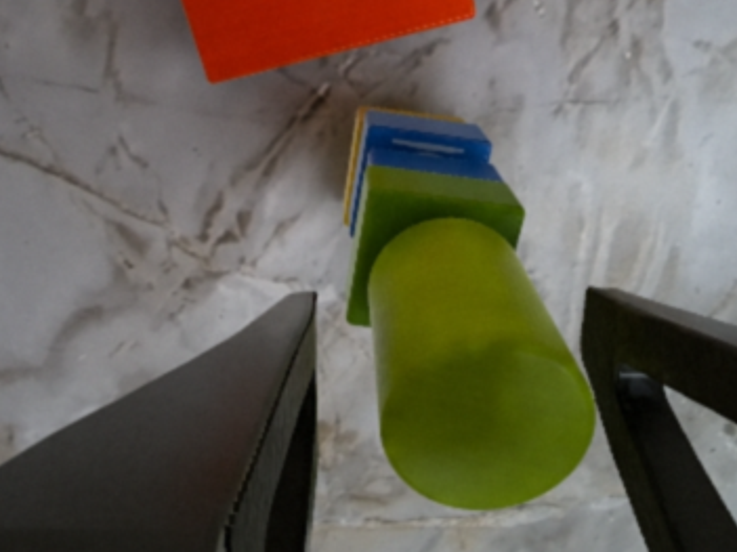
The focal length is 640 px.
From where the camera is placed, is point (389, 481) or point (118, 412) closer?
point (118, 412)

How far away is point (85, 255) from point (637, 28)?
6.31 inches

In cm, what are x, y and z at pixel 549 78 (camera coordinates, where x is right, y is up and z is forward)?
(4.6, 5.2, 16.2)

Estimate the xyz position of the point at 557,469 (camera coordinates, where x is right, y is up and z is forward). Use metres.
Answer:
(0.025, -0.024, 0.093)

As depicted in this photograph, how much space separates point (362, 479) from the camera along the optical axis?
0.227 meters

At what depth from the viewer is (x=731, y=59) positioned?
16.2cm

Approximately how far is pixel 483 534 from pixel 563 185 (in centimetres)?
12.9

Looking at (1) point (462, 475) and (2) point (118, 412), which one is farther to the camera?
(1) point (462, 475)

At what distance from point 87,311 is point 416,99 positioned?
0.114m

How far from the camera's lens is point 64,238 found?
0.584 feet

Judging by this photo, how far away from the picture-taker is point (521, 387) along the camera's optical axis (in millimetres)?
86

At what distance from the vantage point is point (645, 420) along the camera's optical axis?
98mm

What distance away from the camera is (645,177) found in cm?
17.7

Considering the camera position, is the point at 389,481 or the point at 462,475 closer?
the point at 462,475

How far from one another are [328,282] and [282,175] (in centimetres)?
3.5

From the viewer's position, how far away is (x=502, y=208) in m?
0.115

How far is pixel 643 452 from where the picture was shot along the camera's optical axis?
0.096 m
